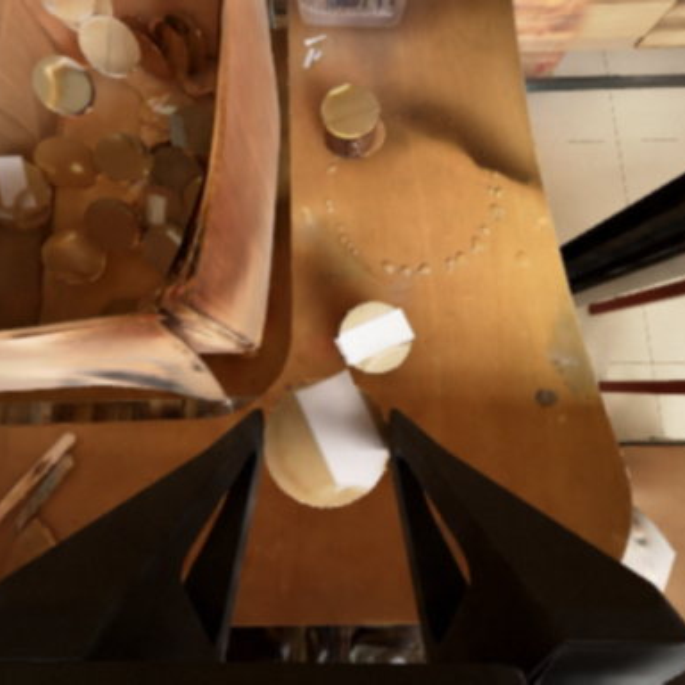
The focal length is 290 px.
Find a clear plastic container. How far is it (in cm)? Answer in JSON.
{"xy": [307, 13], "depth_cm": 28.1}
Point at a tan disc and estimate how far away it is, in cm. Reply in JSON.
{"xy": [325, 437], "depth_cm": 11.4}
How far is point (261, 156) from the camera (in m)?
0.213
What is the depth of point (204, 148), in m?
0.300
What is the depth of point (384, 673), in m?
0.032
